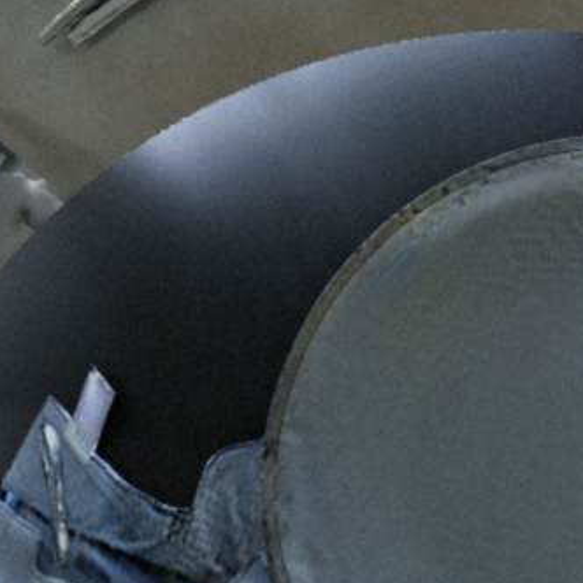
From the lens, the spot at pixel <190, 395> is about 21.8 cm away.
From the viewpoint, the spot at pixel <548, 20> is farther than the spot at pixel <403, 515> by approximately 36.1 cm.
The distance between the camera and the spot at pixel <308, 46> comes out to 62.2 cm.
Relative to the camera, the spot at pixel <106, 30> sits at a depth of 64.2 cm.
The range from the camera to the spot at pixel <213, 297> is 24.5 cm.
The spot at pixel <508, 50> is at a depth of 23.1 cm.
